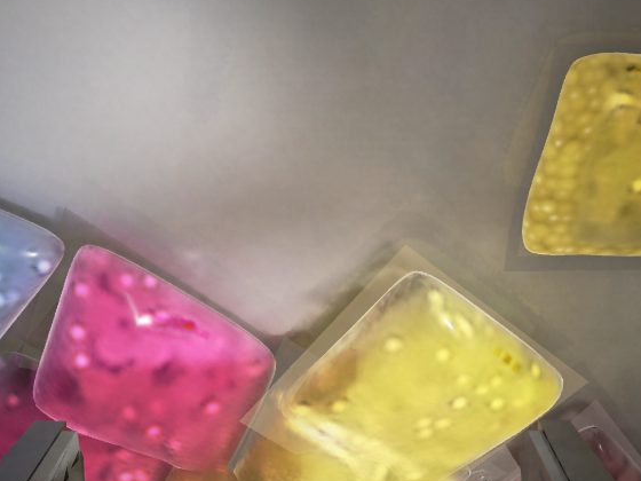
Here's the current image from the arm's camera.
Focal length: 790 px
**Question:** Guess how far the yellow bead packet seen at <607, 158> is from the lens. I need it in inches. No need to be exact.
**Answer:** About 5 in.

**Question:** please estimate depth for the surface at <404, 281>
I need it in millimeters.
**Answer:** About 157 mm.

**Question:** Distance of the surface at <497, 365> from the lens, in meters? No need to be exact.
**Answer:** About 0.16 m.

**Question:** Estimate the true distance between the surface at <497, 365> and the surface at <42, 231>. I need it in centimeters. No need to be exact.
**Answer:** About 9 cm.

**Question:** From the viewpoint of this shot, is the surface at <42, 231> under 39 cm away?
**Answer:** Yes.

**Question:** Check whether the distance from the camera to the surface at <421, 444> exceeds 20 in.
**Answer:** No.

